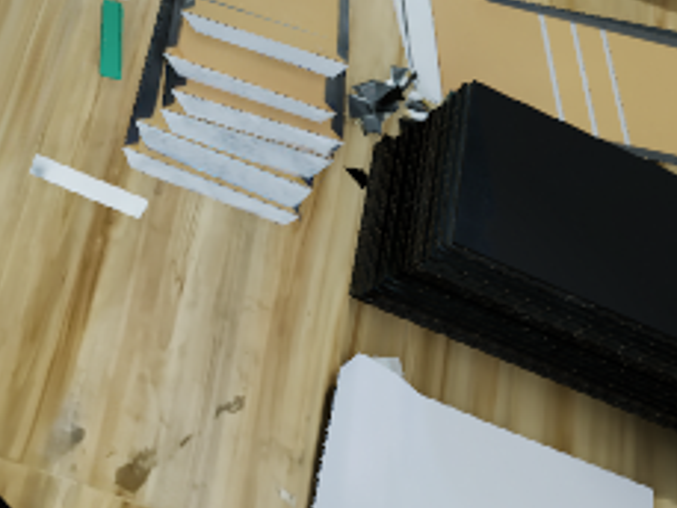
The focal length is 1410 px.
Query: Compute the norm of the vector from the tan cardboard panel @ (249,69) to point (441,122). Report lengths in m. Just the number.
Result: 0.25
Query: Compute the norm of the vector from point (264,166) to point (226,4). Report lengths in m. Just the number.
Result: 0.22
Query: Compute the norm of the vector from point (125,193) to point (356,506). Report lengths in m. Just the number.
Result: 0.42
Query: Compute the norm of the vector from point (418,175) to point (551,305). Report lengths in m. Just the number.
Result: 0.23
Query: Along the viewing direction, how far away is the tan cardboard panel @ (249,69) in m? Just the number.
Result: 1.69
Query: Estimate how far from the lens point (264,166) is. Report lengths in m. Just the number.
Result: 1.65
